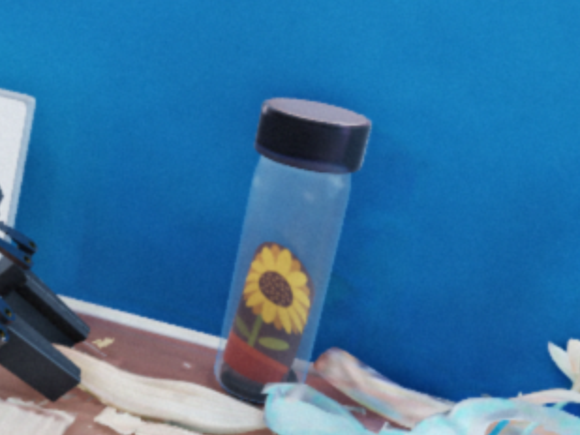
Prompt: Out of the clear bottle at [308, 214] and the spot at [261, 98], which is closer in?
Response: the clear bottle at [308, 214]

Prompt: At what distance from the camera does the spot at [564, 132] appear, in m? A rough figure will do.
Response: 0.51 m

Prompt: The spot at [4, 250] closer than 0.2 m to the lens? (Y/N)
Response: N

Prompt: Estimate how far the clear bottle at [308, 214] lies from the spot at [564, 132] in the physical scene. Report lengths in m. A rough figure will do.
Response: 0.18 m

Prompt: Determine whether the spot at [218, 396] is located at a distance greater than 0.7 m from the camera. (Y/N)
Response: N

Prompt: Estimate how far from the lens the spot at [522, 400] is. Report lengths in m. A rough figure will do.
Response: 0.45 m

Prompt: Distance of the spot at [423, 165] from the lens, in m? A rough figure will do.
Response: 0.53 m

Prompt: How far does the camera sit from the spot at [569, 405], in m? A rough figure will do.
Response: 0.55 m

